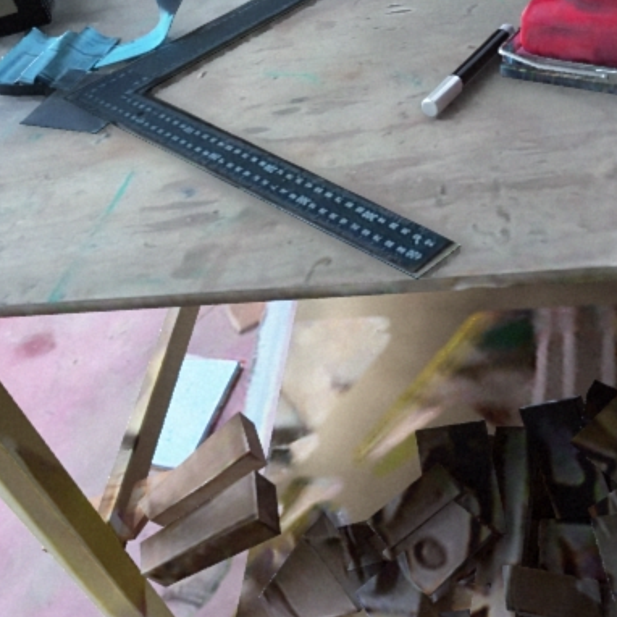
[request] How far into the scene is the black marker at (x=491, y=52), counting from the camera?
[reply] around 0.598 m
[request] At what distance from the camera does the dark grey sandpaper at (x=57, y=107) appear?
[reply] around 0.702 m
[request] From this vantage point, how far off is the red sander at (x=582, y=31)?
[reply] around 0.525 m
[request] In this image, which is closer: the framing square at (x=370, y=235) or the crumpled blue sheet at (x=54, y=58)?
[reply] the framing square
[request] What is the depth value of the surface at (x=34, y=259)?
[reply] around 0.543 m
[request] How far is it from the surface at (x=299, y=25) over to the dark grey sandpaper at (x=57, y=107)?
[reply] around 0.233 m
[request] Say the depth of the surface at (x=299, y=25).
[reply] around 0.731 m
